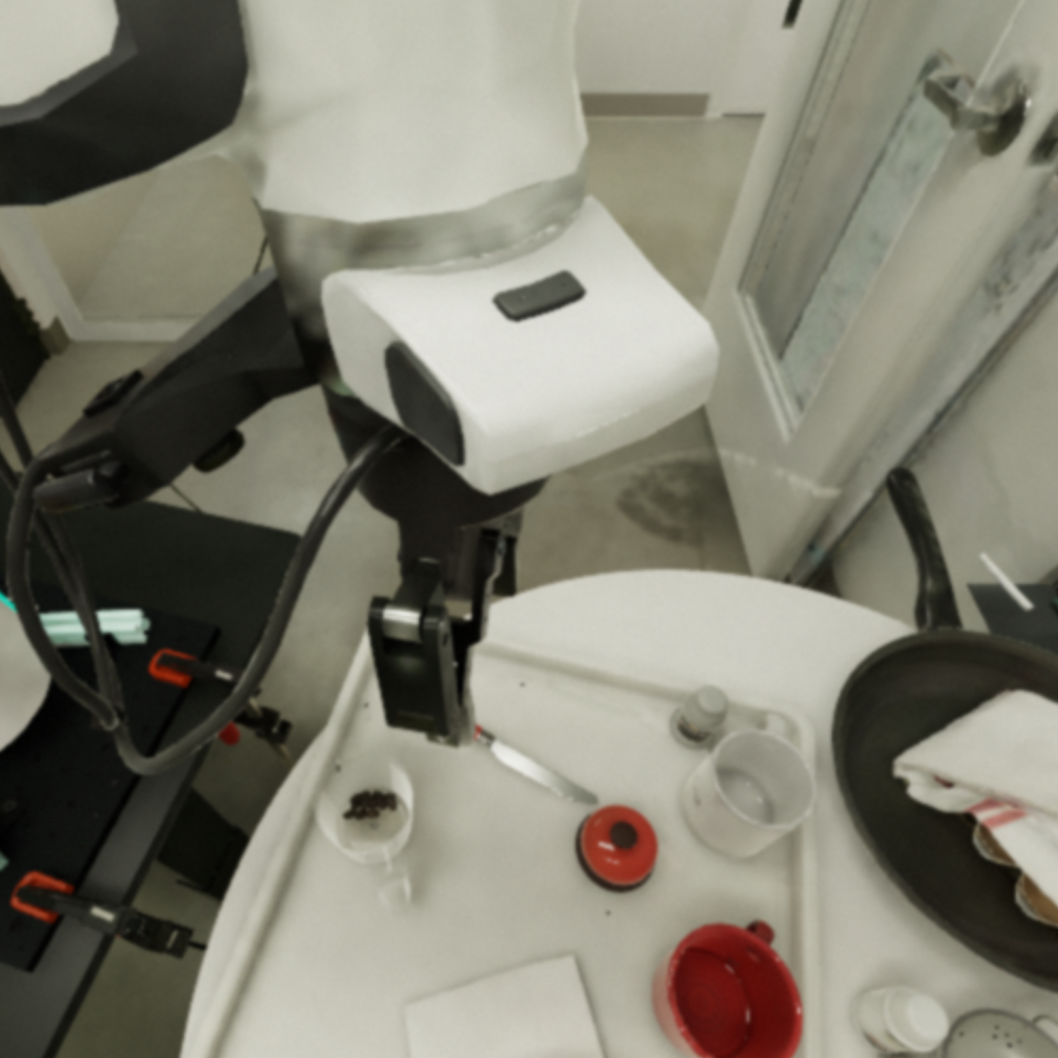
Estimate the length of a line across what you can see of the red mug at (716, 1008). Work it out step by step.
Actual size ≈ 10.7 cm
Endpoints: (662, 1031), (793, 977)
Size in the image = √((793 - 662)² + (1031 - 977)²) = 142 px
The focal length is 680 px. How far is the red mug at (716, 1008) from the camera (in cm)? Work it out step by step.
Distance from the camera = focal length · actual size / size in the image = 680 · 10.7 / 142 = 51.2 cm
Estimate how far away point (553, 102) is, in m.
0.150
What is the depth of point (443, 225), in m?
0.150
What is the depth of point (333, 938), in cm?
56.6
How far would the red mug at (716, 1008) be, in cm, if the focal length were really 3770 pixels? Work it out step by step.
Distance from the camera = focal length · actual size / size in the image = 3770 · 10.7 / 142 = 284.1 cm
